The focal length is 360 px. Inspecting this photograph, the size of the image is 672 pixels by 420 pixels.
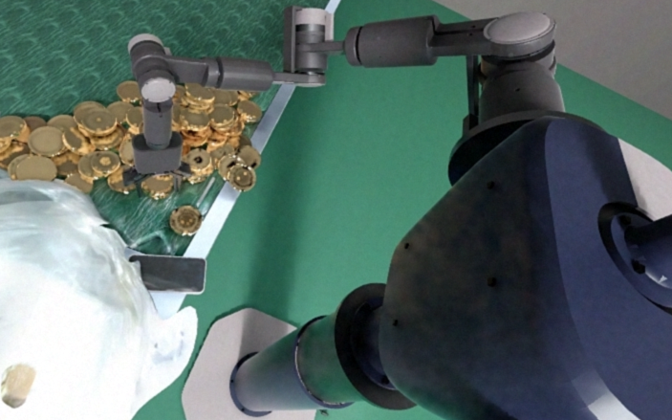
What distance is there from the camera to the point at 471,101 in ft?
2.183

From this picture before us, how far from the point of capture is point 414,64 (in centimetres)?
62.9

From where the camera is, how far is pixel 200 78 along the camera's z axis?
596 millimetres

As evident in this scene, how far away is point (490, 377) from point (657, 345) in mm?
98

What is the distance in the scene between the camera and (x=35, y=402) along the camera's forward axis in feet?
1.734

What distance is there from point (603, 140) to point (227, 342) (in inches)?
54.53

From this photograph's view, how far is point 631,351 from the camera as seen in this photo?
9.95 inches

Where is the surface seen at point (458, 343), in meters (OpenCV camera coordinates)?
(0.092, 0.102, 0.316)

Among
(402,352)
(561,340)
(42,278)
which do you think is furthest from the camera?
(42,278)

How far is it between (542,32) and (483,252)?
38.5cm

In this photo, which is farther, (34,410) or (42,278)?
(42,278)

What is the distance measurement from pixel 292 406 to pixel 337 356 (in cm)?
42.7

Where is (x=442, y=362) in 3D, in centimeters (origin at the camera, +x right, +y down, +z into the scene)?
(8.4, 12.3, 33.2)

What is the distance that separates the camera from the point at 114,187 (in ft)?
2.543

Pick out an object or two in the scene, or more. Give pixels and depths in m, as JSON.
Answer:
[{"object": "phone", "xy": [163, 268], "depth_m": 0.745}]

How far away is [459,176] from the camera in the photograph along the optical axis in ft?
1.673

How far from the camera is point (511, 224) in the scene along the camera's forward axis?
30.8cm

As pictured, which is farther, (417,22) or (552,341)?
(417,22)
